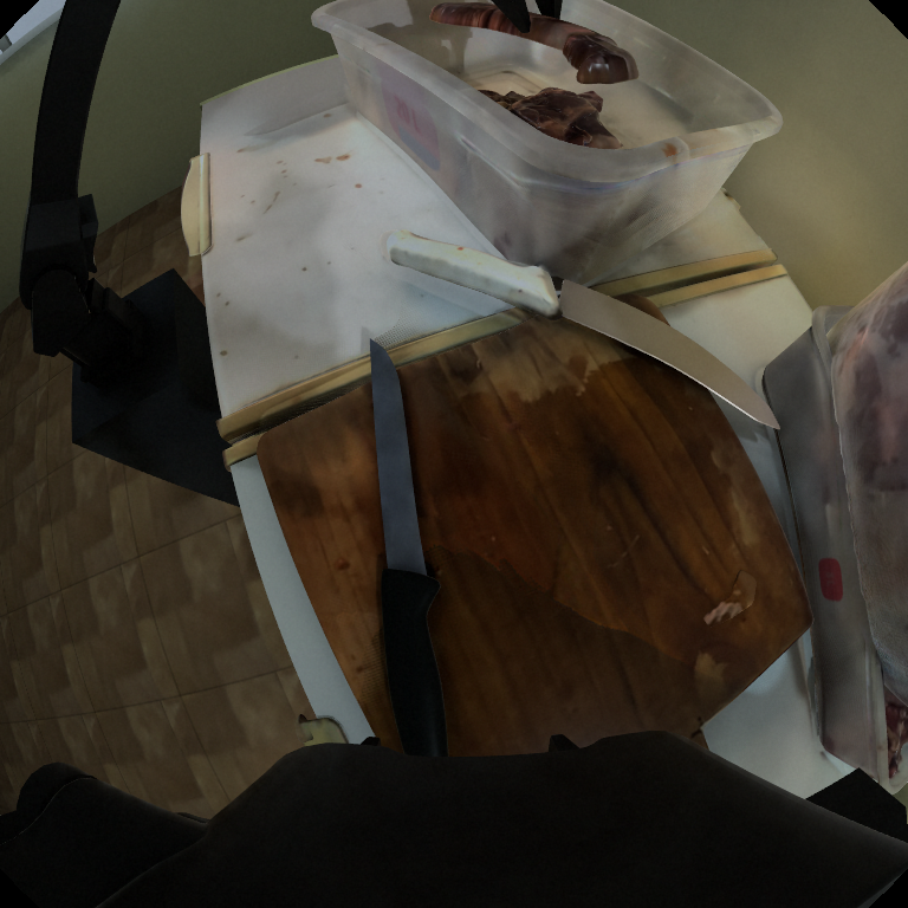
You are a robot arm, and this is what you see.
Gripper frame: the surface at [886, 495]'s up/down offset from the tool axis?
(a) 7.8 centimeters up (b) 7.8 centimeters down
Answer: (a)
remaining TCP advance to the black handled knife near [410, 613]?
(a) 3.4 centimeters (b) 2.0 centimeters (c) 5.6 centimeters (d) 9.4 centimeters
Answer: (d)
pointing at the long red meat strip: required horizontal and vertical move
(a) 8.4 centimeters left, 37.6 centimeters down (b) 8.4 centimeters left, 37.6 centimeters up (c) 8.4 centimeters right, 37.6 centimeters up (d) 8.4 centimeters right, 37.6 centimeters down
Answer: (c)
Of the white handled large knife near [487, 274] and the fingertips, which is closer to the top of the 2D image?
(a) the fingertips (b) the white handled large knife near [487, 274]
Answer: (b)
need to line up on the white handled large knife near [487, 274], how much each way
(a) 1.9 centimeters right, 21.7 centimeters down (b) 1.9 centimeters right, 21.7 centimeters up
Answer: (b)
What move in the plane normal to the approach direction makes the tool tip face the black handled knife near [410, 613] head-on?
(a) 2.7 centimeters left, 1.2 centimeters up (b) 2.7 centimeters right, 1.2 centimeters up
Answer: (a)
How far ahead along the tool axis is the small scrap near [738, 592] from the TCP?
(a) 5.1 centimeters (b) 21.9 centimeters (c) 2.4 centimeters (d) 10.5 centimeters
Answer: (d)
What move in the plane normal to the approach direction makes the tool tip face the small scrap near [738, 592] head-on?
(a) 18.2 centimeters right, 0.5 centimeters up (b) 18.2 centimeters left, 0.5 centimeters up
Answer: (a)
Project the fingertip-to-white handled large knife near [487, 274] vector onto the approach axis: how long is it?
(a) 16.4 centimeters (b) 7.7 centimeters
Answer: (a)
